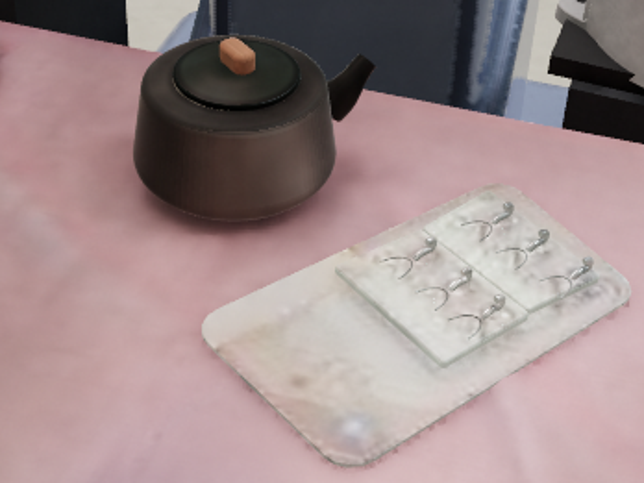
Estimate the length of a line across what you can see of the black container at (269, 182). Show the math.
Physical size ≈ 9.4 cm
Edges: (137, 111), (334, 145)
Size in the image = √((334 − 137)² + (145 − 111)²) = 200 px
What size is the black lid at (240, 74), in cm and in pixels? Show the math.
Physical size ≈ 6.0 cm
Edges: (172, 74), (301, 74)
Size in the image = 301 − 172 = 129 px
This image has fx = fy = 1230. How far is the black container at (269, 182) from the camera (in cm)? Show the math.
Distance = focal length × physical size ÷ size in the image = 1230 × 9.4 ÷ 200 = 57.8 cm
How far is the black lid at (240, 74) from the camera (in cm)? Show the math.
Distance = focal length × physical size ÷ size in the image = 1230 × 6.0 ÷ 129 = 57.2 cm
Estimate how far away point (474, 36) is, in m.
0.88
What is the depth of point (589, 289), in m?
0.58
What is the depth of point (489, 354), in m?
0.53
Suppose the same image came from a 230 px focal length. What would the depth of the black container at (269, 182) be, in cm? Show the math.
Distance = focal length × physical size ÷ size in the image = 230 × 9.4 ÷ 200 = 10.8 cm
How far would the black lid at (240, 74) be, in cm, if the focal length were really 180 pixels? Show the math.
Distance = focal length × physical size ÷ size in the image = 180 × 6.0 ÷ 129 = 8.4 cm
